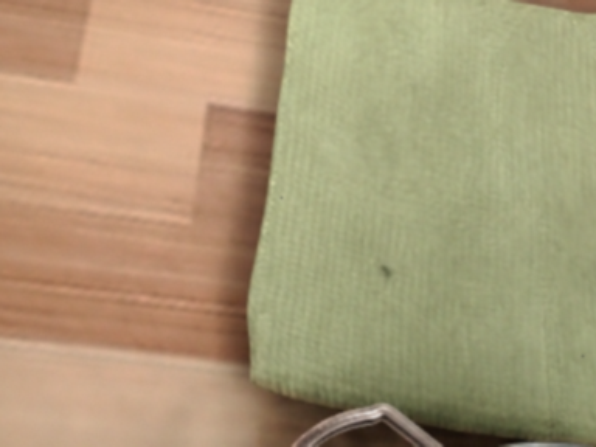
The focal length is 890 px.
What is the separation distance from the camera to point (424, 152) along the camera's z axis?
20.4 cm

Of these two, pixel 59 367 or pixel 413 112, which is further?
pixel 413 112

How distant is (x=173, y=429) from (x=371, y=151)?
75 mm

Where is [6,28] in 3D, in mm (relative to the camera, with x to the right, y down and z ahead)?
(-68, -46, 211)

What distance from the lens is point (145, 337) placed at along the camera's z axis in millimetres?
191

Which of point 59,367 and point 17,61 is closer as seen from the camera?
point 59,367

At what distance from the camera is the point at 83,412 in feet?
0.604

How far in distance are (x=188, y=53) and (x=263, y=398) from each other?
0.084 metres

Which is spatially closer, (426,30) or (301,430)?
(301,430)

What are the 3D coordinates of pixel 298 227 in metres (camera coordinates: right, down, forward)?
(0.000, 0.001, 0.194)

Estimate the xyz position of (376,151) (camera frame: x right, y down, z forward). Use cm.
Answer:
(1.8, -1.7, 20.3)

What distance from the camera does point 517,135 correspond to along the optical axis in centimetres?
20.9

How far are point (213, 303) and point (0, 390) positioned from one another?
4.7 centimetres

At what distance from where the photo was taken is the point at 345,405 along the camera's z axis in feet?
0.602

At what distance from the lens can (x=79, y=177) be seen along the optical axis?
20.1 centimetres

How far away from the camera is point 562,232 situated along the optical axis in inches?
7.94

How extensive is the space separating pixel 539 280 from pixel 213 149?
0.080 m

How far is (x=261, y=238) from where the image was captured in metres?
0.192

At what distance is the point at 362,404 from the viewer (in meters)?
0.183

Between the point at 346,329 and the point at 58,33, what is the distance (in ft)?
0.323

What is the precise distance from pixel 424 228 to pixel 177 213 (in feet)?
0.182
